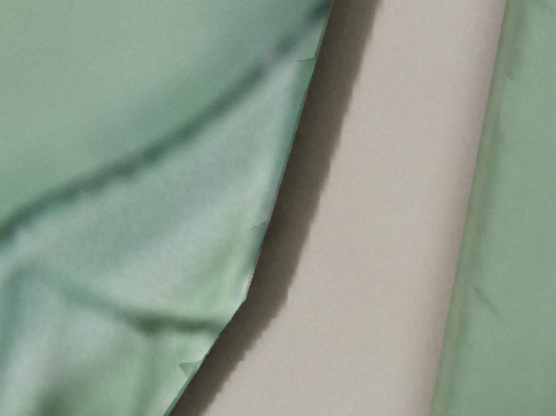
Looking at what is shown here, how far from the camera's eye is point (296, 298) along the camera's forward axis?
175mm

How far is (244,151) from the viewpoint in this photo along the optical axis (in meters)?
0.151

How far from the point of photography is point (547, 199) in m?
0.158

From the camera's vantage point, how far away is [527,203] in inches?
6.23

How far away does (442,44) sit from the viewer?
0.172 meters

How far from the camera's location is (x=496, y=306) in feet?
0.523

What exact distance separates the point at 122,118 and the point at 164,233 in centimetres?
1.2

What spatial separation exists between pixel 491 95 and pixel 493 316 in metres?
0.025

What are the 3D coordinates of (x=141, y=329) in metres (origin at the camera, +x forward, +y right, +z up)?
(0.157, -0.014, -0.013)

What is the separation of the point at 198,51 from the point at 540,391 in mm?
50

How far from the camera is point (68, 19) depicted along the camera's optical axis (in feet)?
0.499

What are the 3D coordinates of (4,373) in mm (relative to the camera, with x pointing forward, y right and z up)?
(160, -29, -17)

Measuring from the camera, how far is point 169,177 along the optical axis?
0.152 m
